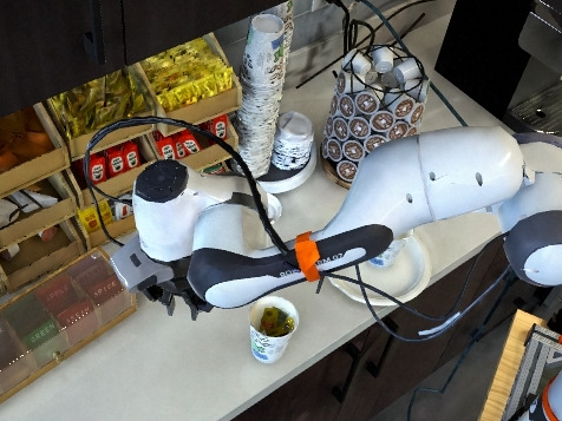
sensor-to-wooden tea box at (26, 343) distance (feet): 4
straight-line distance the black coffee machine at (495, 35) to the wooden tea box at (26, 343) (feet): 4
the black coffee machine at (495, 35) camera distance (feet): 6
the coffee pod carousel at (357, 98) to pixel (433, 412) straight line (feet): 4
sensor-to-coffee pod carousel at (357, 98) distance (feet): 5
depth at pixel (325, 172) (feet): 6
